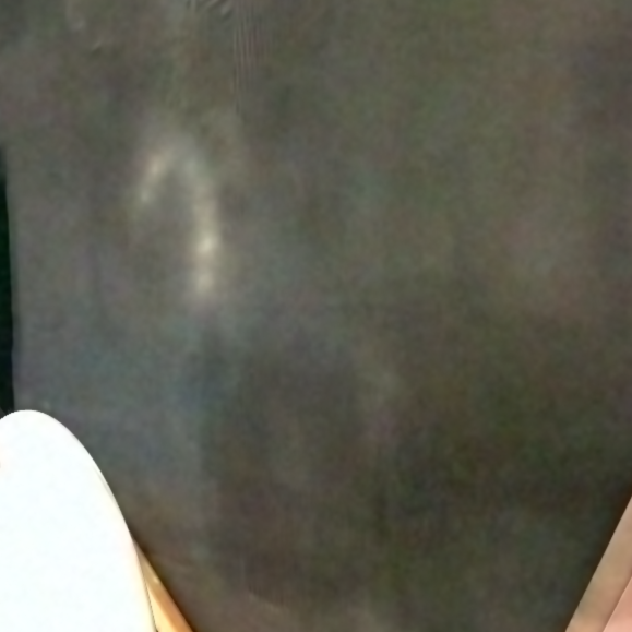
> How much distance separates the camera from the white plate at pixel (51, 501)?
Roughly 0.162m.
> The spot at (356, 63) or the spot at (46, 579): which one is nearer the camera?
The spot at (46, 579).
> the depth at the spot at (243, 490)?
Roughly 0.272m.
> What's the camera's distance to the spot at (524, 346)?
Roughly 0.176m.
> Determine the distance from the white plate at pixel (51, 501) to the spot at (348, 21).
Roughly 0.161m.
